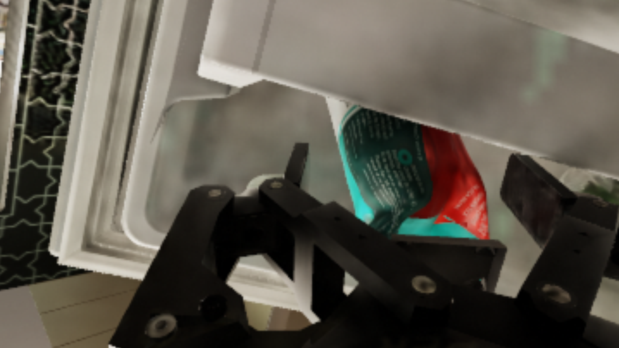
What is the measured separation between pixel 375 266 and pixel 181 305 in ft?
0.13

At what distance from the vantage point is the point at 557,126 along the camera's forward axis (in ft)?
0.43

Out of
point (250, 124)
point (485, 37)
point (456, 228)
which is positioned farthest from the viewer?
point (250, 124)

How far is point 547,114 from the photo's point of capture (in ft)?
0.43

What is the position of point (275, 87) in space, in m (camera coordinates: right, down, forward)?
(-0.023, -0.059, 0.235)

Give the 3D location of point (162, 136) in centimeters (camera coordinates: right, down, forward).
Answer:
(-7.4, -1.9, 18.0)

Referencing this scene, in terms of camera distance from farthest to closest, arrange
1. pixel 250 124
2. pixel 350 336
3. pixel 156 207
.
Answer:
pixel 250 124, pixel 156 207, pixel 350 336

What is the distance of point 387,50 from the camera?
4.68 inches

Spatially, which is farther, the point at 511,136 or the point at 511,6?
the point at 511,6

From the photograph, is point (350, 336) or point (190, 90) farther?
point (190, 90)

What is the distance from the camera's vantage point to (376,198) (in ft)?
0.49

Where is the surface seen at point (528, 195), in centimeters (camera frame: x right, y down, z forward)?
(8.2, 0.8, 13.5)

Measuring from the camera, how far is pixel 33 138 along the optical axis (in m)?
1.17

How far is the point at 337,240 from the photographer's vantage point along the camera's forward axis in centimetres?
8.5

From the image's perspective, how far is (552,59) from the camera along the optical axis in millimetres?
125

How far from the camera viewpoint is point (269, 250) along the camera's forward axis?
0.12 metres

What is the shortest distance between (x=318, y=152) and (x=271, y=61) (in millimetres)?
137

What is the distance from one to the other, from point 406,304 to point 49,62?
139.9cm

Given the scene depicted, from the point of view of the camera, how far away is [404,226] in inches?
5.89

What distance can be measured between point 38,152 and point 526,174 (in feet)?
4.76

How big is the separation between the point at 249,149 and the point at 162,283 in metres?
0.17

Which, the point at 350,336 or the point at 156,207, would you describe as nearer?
the point at 350,336
